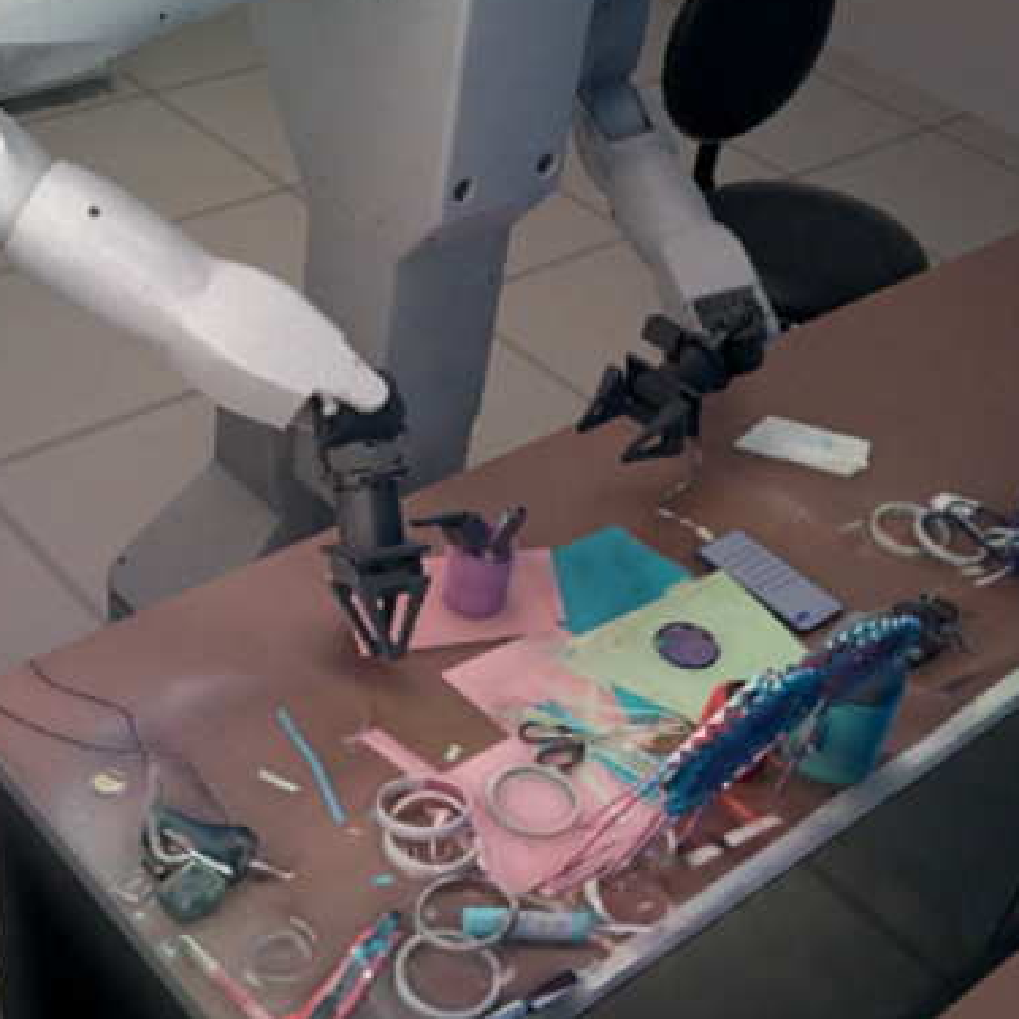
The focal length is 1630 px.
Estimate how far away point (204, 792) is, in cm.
150.9
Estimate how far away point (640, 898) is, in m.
1.461
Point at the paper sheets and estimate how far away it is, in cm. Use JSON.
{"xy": [581, 567], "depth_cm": 179.9}
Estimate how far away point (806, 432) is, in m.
2.031
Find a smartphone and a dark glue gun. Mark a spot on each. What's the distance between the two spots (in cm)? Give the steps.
Smartphone: at (768, 589), depth ~ 178.7 cm
Dark glue gun: at (199, 887), depth ~ 139.5 cm
Difference across the image ~ 64.3 cm
Depth difference = 178.7 - 139.5 = 39.2 cm
Straight-line distance = sqrt(difference across the image**2 + depth difference**2) = sqrt(64.3**2 + 39.2**2) = 75.3 cm
